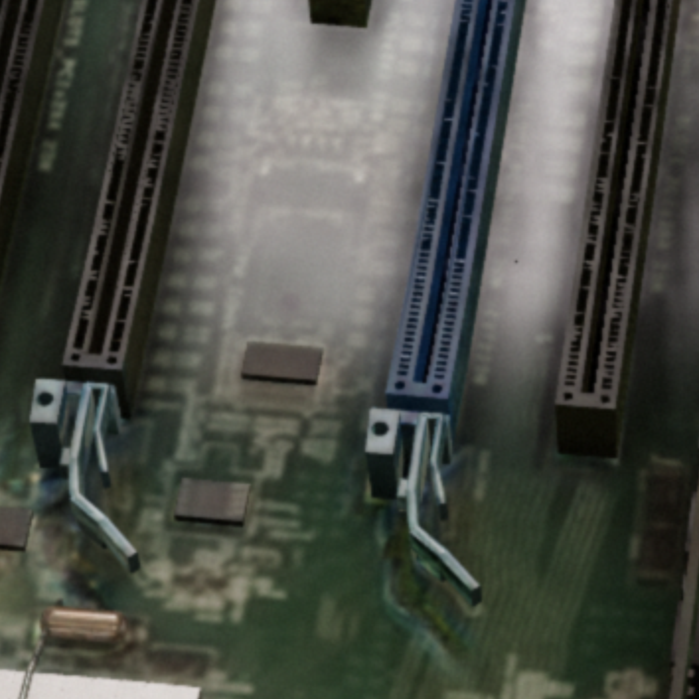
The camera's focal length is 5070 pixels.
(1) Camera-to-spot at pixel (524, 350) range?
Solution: 64.1 cm
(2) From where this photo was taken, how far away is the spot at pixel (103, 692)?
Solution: 61.1 cm
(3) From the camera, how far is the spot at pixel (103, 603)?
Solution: 62.5 cm
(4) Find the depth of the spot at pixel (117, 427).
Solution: 63.7 cm
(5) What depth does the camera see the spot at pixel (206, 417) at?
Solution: 63.9 cm
